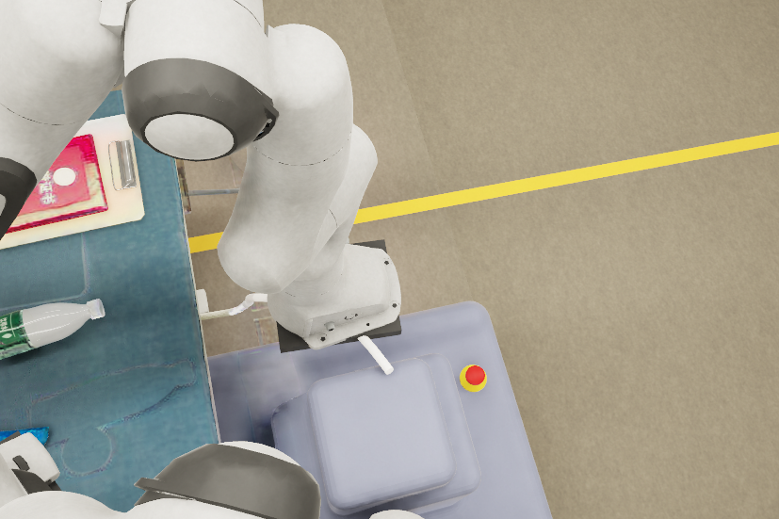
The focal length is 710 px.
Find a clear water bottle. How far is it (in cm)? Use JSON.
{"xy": [0, 336], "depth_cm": 108.3}
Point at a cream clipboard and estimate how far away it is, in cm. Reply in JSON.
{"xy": [105, 136], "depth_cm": 129.8}
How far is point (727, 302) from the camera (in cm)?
210.5
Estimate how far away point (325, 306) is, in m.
1.103
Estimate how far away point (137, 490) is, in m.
1.077
